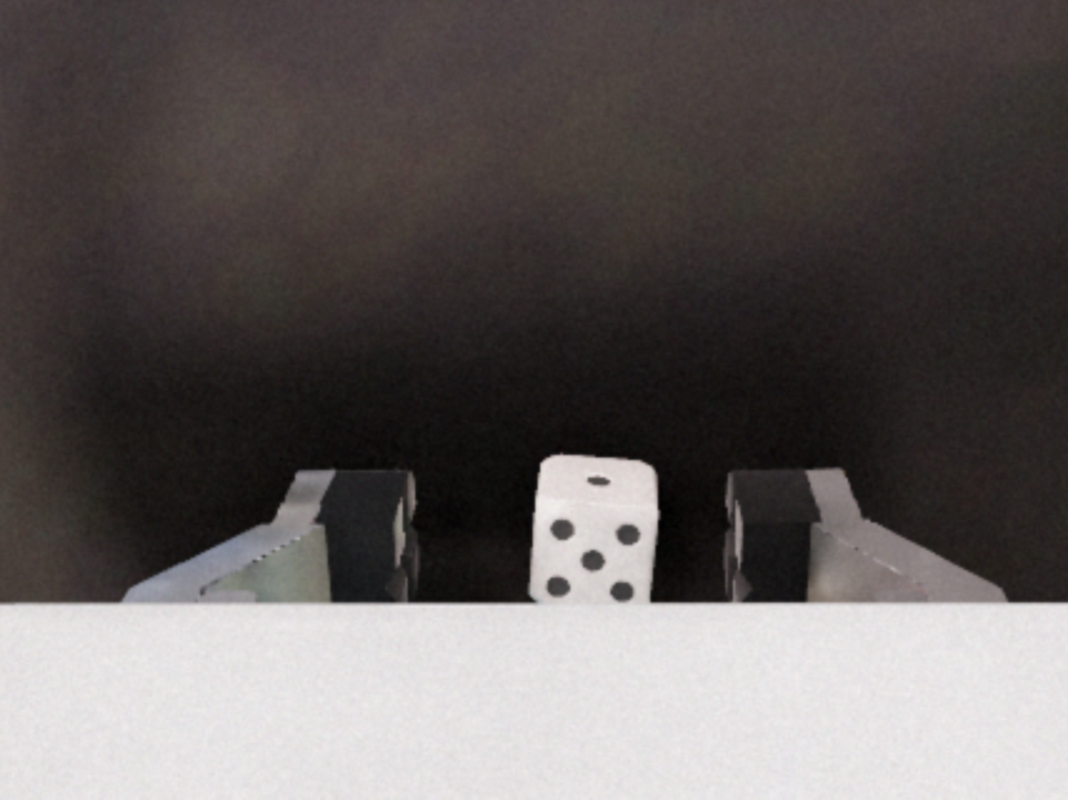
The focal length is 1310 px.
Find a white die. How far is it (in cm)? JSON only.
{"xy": [576, 528], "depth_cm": 16.7}
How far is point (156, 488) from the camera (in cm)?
18.4
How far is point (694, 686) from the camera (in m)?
0.109
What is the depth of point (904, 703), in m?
0.106
